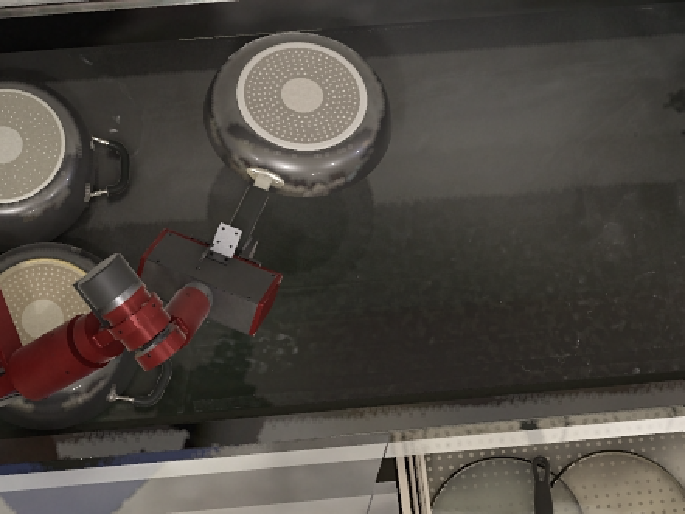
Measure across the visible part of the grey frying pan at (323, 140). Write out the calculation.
Actual size ≈ 22.6 cm
Edge pixels: (223, 161), (374, 69)
Apparent size = √((374 − 223)² + (161 − 69)²) = 177 px
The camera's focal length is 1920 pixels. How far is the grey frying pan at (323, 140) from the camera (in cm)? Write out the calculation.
Distance = focal length × actual size ÷ apparent size = 1920 × 22.6 ÷ 177 = 245.2 cm
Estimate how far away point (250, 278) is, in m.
2.195
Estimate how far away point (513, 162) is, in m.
2.567
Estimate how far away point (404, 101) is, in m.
2.592
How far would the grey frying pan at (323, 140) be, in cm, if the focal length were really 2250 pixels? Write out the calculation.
Distance = focal length × actual size ÷ apparent size = 2250 × 22.6 ÷ 177 = 287.3 cm
